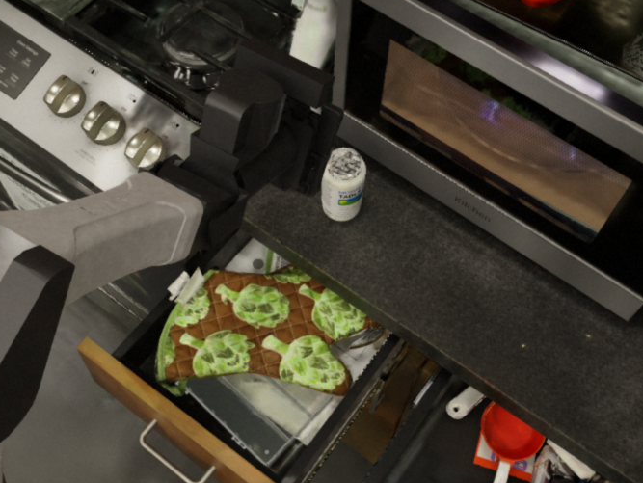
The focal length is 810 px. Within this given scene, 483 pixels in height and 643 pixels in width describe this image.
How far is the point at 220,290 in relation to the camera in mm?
1074

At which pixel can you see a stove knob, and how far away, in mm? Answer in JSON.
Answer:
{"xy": [111, 124], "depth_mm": 1011}

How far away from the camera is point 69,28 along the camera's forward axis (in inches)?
42.08

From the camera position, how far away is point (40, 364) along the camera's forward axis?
0.498 m

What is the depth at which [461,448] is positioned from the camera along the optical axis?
1.041m

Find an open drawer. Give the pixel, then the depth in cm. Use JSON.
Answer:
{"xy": [218, 449], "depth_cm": 94.9}

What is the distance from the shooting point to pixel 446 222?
3.433 ft

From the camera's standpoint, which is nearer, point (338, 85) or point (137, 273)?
point (338, 85)

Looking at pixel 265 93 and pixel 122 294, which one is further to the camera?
pixel 122 294

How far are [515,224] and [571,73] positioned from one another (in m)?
0.240

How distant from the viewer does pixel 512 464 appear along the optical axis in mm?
996

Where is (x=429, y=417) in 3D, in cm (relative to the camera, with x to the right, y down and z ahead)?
(14.0, 22.9, 105.9)

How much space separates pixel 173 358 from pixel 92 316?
92.9 centimetres

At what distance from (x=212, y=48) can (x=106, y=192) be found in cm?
55.2

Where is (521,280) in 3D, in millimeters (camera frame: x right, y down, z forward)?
(246, 48, 1009)

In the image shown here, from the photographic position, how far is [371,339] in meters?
1.045

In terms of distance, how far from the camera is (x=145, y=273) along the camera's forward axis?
1355 mm

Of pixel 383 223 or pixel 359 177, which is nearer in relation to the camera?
pixel 359 177

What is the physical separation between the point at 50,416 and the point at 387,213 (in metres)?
1.075
